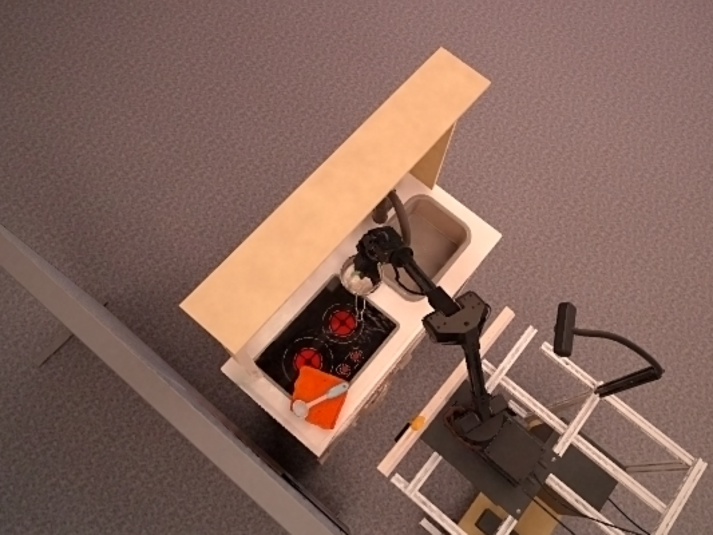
Input: Is pixel (665, 323) nearer to the camera than the orange square slab near (317, 384), or the other way round?
(a) the orange square slab near (317, 384)
(b) pixel (665, 323)
Output: a
Input: Give the depth of pixel (700, 305) relative to the camera.
(a) 6.8 ft
(b) 4.8 ft
Output: a
Input: Calculate the distance from the orange square slab near (317, 384) to pixel (498, 74).
(a) 1.1 ft
(b) 0.5 ft
(c) 2.4 ft
(d) 5.3 ft
Output: d
Input: Depth reading at pixel (547, 288)?
(a) 6.8 ft
(b) 11.3 ft
Output: a
Input: How far off is pixel (286, 360) from whoever took this picture?
(a) 18.3 ft
(b) 8.9 ft
(c) 4.3 ft
(d) 2.1 ft
Output: c
Input: Give the depth of pixel (151, 14) relative to the camera.
(a) 7.9 ft
(b) 16.4 ft
(c) 34.2 ft
(d) 71.2 ft
Output: a
